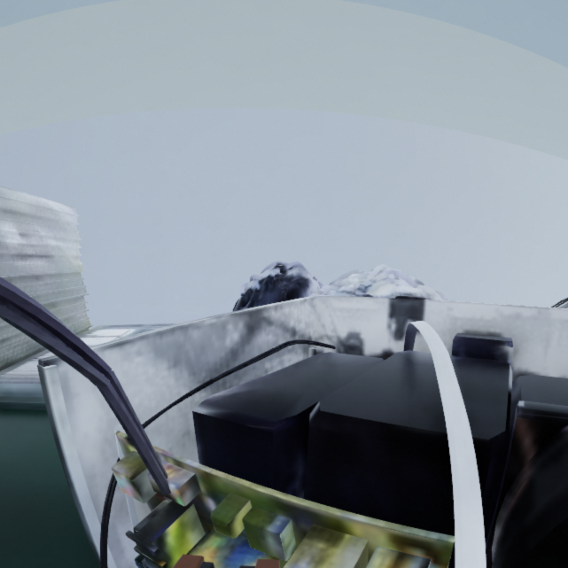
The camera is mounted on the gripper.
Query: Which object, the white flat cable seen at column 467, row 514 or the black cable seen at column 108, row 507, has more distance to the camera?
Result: black cable
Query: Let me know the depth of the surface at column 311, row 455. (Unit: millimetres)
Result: 114
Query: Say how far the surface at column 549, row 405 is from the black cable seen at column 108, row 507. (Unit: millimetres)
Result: 137
